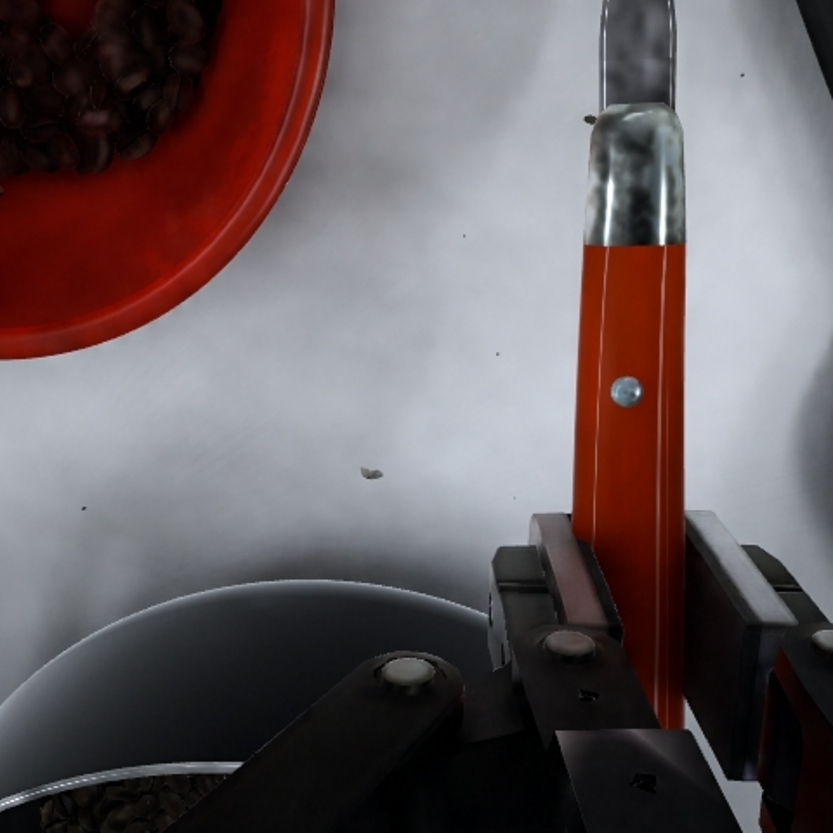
claw alignment to the beans at (153, 33): Left by 8.9 cm, then up by 7.7 cm
the beans at (153, 33) axial distance ahead of gripper: 13.5 cm
